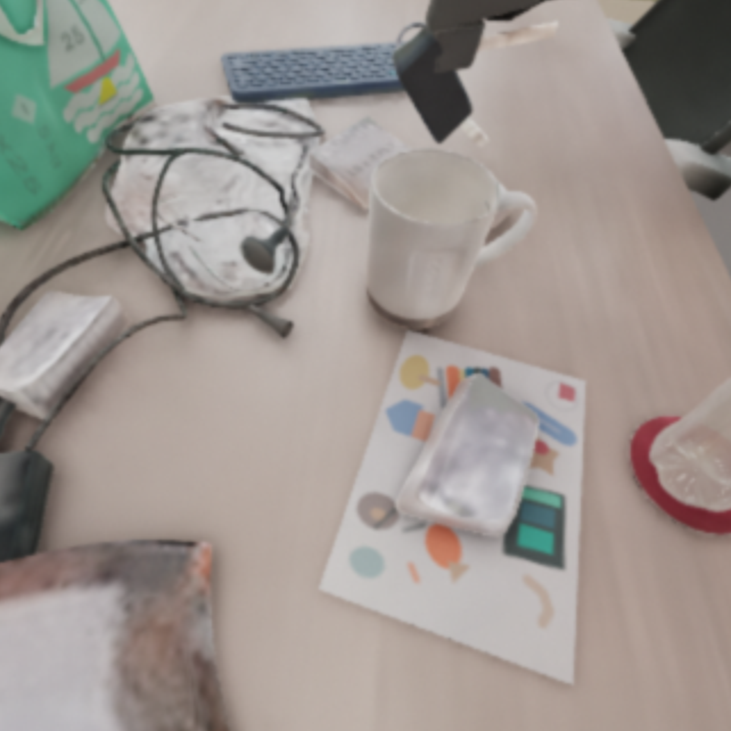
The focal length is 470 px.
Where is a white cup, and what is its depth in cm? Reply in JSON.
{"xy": [442, 194], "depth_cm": 36.7}
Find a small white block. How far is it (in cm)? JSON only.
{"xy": [96, 322], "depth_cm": 34.4}
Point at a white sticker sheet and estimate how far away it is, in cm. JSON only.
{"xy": [483, 588], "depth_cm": 28.4}
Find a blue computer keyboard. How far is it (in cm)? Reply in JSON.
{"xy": [253, 67], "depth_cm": 58.9}
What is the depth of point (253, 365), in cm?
36.4
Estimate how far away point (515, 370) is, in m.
0.372
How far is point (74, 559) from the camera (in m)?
0.250
